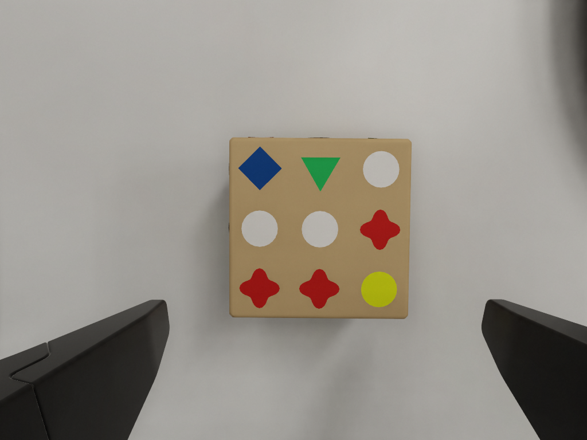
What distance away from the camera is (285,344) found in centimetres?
19.6

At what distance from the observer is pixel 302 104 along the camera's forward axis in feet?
0.627

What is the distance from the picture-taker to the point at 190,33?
190 mm

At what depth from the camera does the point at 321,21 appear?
189 millimetres

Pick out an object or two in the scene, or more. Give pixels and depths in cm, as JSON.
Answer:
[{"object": "tan puzzle cube", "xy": [345, 226], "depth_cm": 13.8}]

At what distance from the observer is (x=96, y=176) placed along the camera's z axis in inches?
7.58

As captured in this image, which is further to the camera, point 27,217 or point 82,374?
point 27,217

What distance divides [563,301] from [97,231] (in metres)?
0.203

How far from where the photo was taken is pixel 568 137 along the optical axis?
192mm

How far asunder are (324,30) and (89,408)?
164 millimetres

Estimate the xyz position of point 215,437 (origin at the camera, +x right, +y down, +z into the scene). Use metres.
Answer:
(-0.034, 0.095, 0.198)

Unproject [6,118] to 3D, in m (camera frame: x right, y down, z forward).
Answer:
(-0.122, -0.043, 0.191)

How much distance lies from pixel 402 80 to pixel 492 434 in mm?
159

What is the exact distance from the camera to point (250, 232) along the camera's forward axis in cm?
13.8

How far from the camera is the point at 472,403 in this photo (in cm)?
19.8

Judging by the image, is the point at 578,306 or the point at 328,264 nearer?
the point at 328,264

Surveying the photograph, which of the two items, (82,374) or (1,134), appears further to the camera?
(1,134)

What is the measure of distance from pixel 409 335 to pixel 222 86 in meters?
0.134
